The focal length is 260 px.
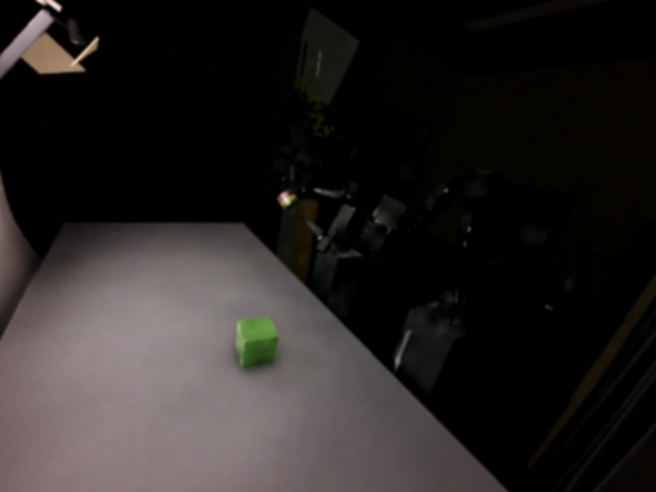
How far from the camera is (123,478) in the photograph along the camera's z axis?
0.29m

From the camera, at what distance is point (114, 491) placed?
10.86 inches

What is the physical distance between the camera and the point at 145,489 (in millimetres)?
283

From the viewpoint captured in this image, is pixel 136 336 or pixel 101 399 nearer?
pixel 101 399

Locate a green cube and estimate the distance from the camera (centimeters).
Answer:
(252,350), 45.4 centimeters

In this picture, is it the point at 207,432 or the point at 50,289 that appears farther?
the point at 50,289

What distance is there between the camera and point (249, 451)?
13.48 inches

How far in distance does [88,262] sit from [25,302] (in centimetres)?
18.3

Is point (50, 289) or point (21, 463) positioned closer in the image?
point (21, 463)

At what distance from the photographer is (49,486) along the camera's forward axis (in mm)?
266

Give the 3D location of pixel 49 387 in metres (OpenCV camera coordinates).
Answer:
(-0.399, 0.202, 0.356)

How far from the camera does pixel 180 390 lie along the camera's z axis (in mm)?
398

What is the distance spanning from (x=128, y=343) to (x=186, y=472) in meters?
0.26

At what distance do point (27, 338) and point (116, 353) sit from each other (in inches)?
5.82

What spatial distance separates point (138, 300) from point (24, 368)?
20.3cm

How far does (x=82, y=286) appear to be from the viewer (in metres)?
0.57

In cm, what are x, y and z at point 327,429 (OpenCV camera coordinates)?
(-0.3, 27.5, 39.4)

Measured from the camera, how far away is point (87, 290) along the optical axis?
55.8 cm
